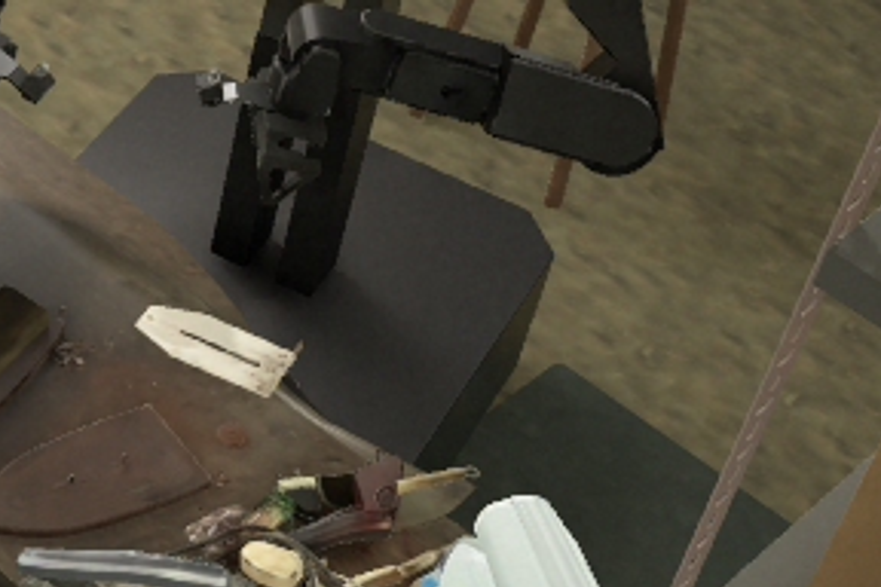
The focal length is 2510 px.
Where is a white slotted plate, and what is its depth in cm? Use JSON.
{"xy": [178, 343], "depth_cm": 267.4}
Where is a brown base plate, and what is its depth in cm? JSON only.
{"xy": [32, 356], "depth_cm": 261.9}
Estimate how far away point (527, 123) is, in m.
2.542
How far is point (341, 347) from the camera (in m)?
3.129
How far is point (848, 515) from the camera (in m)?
1.788
